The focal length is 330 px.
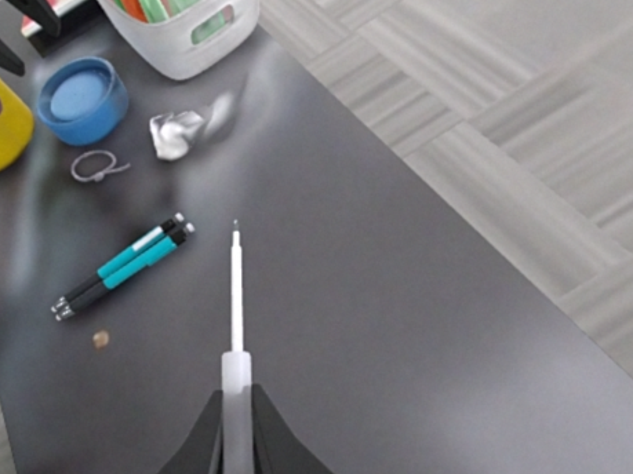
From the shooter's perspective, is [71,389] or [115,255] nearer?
[71,389]

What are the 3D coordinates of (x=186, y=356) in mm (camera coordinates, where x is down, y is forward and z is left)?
(93, 228, 101)

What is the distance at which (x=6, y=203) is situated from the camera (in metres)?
0.290

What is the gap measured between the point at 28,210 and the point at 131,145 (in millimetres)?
128

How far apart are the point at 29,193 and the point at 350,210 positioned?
1.068 ft

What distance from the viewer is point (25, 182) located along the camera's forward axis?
30.2 cm

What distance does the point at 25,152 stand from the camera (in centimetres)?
32.0

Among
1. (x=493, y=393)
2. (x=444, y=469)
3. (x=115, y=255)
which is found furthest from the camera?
(x=115, y=255)

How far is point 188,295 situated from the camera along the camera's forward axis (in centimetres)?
25.0

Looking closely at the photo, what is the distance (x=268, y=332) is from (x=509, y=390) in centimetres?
15.4

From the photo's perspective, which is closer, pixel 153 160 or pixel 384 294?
pixel 384 294

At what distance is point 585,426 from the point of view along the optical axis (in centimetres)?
22.2

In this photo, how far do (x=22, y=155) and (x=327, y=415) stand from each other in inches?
16.21

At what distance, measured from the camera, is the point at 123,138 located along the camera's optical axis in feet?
1.066

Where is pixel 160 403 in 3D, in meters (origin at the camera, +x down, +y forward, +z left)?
(0.125, 0.211, 0.117)

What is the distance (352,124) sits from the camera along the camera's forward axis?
12.78 inches

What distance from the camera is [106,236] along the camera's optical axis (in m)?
0.274
